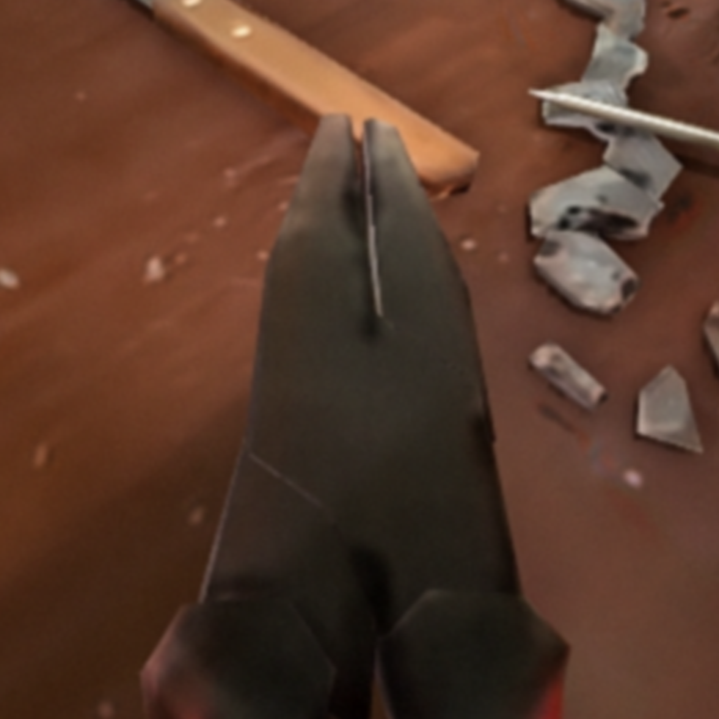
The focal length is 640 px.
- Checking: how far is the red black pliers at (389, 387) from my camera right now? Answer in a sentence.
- Judging by eye, the red black pliers at (389, 387) are 8.0 cm from the camera.
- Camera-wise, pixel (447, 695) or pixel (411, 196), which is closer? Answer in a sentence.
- Pixel (447, 695) and pixel (411, 196) differ in depth, and the closer of them is pixel (447, 695).
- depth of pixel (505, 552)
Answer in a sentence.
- The z-distance from the camera to pixel (505, 552) is 7.4 cm.
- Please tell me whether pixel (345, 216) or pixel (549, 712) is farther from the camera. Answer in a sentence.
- Between pixel (345, 216) and pixel (549, 712), the more distant from the lens is pixel (345, 216).
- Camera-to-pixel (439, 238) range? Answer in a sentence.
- Pixel (439, 238) sits 9.0 cm from the camera.
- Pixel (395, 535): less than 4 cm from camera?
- no
